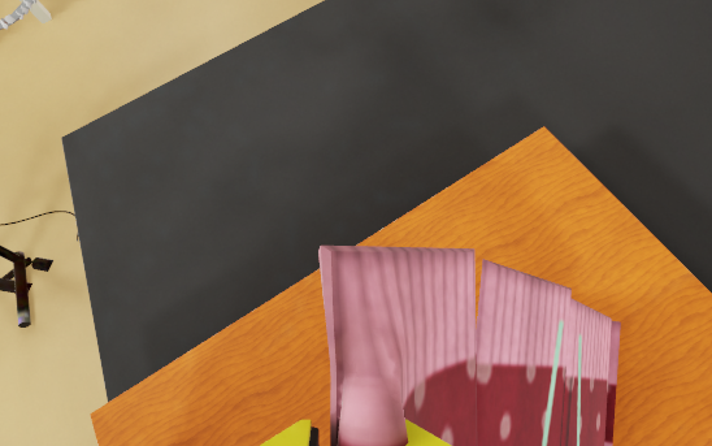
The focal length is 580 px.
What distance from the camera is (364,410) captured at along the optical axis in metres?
0.099

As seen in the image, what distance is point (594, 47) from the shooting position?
54.4 cm

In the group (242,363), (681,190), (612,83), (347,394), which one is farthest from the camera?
(612,83)

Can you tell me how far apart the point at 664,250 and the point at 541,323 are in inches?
7.93

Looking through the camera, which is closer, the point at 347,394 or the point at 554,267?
the point at 347,394

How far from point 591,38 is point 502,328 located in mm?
451

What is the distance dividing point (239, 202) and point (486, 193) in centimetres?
25.4

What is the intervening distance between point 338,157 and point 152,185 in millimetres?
200

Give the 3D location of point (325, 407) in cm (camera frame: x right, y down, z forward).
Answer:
(-2.0, 11.9, 38.1)

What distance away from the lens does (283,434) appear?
102 millimetres

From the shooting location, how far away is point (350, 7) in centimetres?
64.8

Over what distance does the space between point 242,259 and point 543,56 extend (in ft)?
1.131

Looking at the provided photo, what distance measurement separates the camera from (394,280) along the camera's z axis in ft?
0.428

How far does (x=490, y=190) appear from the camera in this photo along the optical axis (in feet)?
1.378

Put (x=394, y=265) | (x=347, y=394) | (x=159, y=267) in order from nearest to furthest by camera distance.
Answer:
(x=347, y=394) → (x=394, y=265) → (x=159, y=267)

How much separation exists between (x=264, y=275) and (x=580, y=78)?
0.341 m

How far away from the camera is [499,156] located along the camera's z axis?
43.0cm

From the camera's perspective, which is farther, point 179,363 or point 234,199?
point 234,199

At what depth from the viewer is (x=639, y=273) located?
0.369 metres

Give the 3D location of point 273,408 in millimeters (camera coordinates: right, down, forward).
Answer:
(-55, 122, 389)

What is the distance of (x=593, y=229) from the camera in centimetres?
38.9

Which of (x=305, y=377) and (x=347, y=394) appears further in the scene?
(x=305, y=377)

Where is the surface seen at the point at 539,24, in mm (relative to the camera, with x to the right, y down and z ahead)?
(183, -198, 572)
